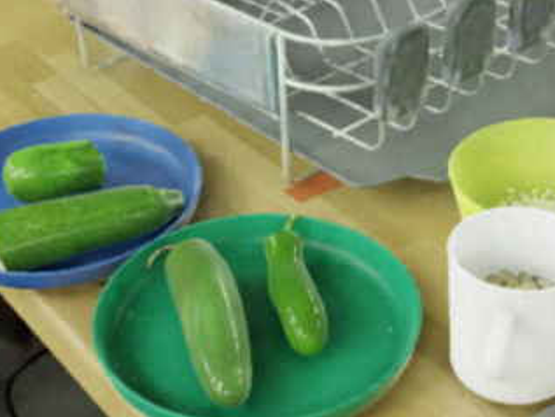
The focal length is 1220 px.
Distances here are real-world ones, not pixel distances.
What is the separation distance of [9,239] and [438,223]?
27.2 centimetres

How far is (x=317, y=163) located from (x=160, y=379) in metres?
0.196

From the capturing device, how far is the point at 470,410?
2.129ft

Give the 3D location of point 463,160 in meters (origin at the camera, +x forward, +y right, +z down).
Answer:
(0.776, 0.117, -0.030)

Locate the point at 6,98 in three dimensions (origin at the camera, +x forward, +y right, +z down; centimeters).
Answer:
(95.2, -21.5, -8.7)

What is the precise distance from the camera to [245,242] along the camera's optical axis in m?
0.769

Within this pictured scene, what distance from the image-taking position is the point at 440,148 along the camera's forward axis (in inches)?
32.21

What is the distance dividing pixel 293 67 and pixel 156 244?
8.68 inches

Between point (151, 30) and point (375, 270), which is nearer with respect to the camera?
point (375, 270)

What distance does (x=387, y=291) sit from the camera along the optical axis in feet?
2.377

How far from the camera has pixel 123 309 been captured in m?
0.722

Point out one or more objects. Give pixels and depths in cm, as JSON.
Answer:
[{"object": "white mug", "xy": [529, 351], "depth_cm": 62.1}, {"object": "yellow bowl", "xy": [517, 142], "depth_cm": 79.8}, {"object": "zucchini", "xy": [58, 218], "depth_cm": 74.7}, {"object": "long light green vegetable", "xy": [207, 318], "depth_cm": 66.1}, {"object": "dark green vegetable", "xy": [293, 284], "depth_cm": 69.5}, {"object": "grey dish rack", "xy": [186, 35], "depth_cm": 83.1}]

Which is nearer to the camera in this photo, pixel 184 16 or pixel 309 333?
pixel 309 333

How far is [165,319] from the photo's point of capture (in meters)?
0.716

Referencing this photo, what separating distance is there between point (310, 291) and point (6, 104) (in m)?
0.367

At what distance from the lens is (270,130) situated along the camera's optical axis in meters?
0.839

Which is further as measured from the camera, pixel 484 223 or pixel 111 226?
pixel 111 226

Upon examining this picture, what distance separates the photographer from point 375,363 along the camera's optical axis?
67.7cm
